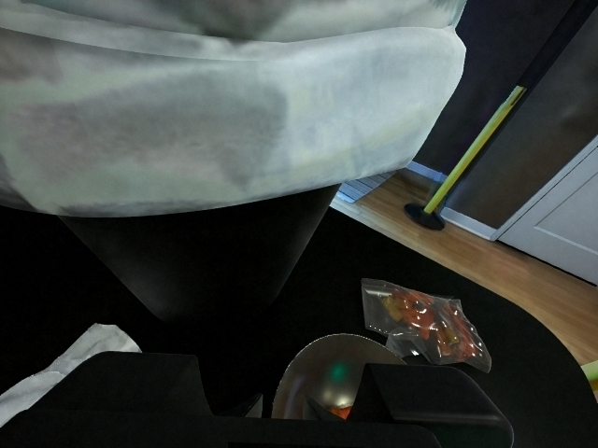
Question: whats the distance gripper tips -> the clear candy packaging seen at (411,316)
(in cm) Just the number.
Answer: 18.7

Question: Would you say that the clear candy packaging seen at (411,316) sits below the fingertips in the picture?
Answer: no

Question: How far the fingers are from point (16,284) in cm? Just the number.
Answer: 28.8

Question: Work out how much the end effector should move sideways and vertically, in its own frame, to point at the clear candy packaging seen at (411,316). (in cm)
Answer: right: 13.8, then down: 3.1

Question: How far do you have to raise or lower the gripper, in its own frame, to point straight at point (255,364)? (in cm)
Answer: down: 4.6

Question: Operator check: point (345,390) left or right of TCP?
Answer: right

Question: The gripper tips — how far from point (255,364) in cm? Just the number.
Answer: 9.1

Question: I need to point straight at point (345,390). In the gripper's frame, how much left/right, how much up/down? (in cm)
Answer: right: 5.0, then down: 5.9

